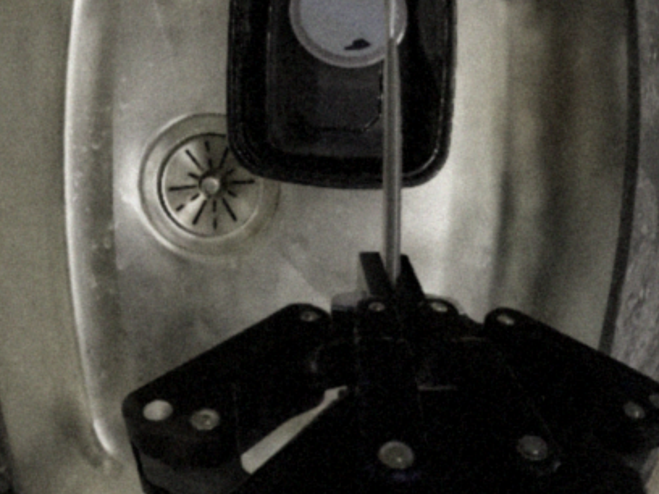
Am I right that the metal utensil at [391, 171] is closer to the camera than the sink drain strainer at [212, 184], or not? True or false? True.
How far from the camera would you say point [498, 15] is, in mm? 356
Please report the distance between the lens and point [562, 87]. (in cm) 32.6
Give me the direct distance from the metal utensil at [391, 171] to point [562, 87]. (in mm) 248
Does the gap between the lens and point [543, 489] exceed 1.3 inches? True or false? True.
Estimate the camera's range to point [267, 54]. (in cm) 35.3
